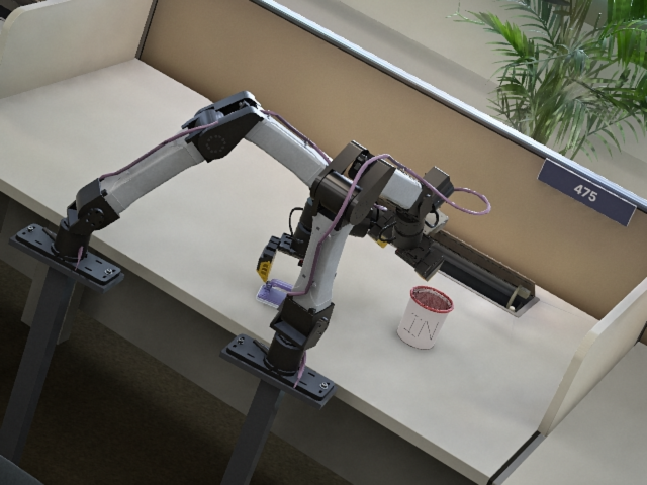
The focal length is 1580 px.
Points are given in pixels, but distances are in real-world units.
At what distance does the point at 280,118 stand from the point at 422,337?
55.1 centimetres

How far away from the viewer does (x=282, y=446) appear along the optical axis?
4192mm

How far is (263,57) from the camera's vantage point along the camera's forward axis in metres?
3.796

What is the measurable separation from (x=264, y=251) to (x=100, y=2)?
3.004 ft

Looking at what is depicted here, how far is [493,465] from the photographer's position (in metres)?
2.882

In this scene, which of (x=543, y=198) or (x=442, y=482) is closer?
(x=543, y=198)

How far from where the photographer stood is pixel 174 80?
12.809 ft

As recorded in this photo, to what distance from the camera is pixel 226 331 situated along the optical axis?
406.7cm

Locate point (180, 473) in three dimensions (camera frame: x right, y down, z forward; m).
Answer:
(-0.356, 0.575, 3.945)

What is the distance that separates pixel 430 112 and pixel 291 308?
95.1 centimetres

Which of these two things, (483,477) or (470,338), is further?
(470,338)

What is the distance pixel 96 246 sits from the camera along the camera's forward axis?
312.2cm

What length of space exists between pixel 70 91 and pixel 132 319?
0.787m

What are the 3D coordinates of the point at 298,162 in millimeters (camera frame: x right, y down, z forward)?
(-46, -149, 2938)

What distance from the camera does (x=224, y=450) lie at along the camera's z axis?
4091mm

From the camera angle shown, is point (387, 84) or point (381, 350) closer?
point (381, 350)

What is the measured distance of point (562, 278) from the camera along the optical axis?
11.739 ft
